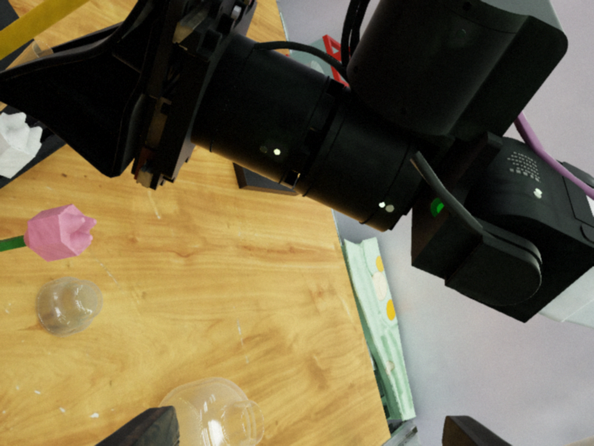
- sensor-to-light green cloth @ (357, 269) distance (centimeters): 86.0
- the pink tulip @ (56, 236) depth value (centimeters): 23.8
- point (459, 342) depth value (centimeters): 86.1
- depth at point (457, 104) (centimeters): 24.7
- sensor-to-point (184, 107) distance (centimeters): 25.9
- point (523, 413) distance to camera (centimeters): 81.7
